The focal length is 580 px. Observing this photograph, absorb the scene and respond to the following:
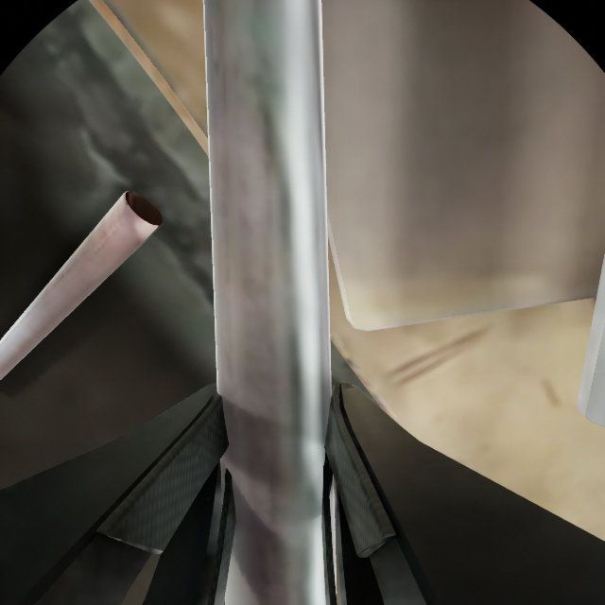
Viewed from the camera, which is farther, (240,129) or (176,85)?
(176,85)

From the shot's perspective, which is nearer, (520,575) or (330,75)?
(520,575)

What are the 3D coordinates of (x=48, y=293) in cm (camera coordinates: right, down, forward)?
(-13.3, -0.5, 30.3)

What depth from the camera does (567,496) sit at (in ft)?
0.60

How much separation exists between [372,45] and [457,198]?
0.114 feet

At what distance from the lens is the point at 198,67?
0.415 ft

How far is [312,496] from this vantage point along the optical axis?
0.10 m

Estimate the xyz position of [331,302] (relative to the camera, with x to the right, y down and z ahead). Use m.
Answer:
(0.008, 0.000, 0.152)

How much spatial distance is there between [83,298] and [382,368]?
0.664ft

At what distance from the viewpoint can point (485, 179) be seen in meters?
0.12

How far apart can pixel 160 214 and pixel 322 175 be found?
0.23m

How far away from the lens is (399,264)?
12.6 centimetres

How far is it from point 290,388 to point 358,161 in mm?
51

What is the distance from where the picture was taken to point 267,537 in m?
0.10

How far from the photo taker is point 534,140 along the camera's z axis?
0.12 meters

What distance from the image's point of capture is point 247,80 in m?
0.07
